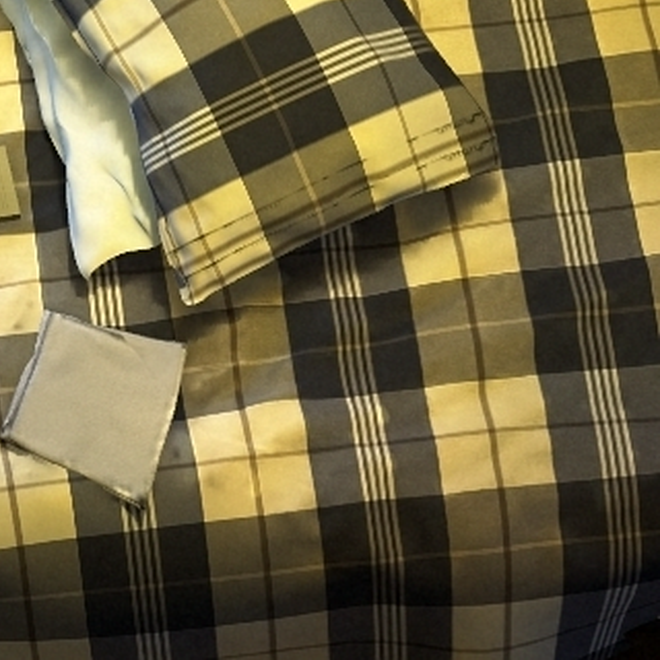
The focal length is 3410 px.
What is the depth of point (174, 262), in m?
4.354
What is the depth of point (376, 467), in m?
4.291
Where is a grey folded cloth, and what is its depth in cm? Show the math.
Location: (112, 399)
Edge pixels: (18, 382), (168, 427)
Apparent size = sqrt((168 - 18)^2 + (427 - 382)^2) = 157 px
Physical size ≈ 20.2 cm
Depth = focal length * physical size / apparent size = 3410 * 20.2 / 157 = 438.7 cm
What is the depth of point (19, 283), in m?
4.443
